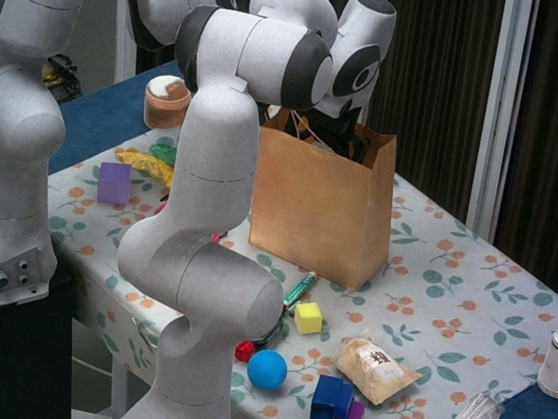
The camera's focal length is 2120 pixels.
- Estimate depth: the purple block located at (110, 185).
(1) 5.6 m
(2) 3.6 m
- 2
- Estimate depth: the food bag located at (373, 384).
(1) 3.3 m
(2) 2.2 m
- 1
- Estimate depth: pixel (29, 216).
(1) 3.4 m
(2) 15.1 m
(3) 5.5 m
(4) 9.1 m
- 1
- Estimate depth: the blue ball located at (274, 373).
(1) 0.8 m
(2) 3.3 m
(3) 1.6 m
- 2
- Estimate depth: pixel (169, 260).
(1) 2.9 m
(2) 1.8 m
(3) 1.1 m
- 1
- Estimate depth: pixel (288, 51).
(1) 1.3 m
(2) 2.8 m
- 2
- So how much further back is pixel (261, 404) than pixel (275, 44), then?
(1) 0.5 m
(2) 1.6 m
(3) 0.7 m
(4) 1.1 m
- 1
- Camera-to-pixel (331, 277) range?
(1) 2.0 m
(2) 3.5 m
- 2
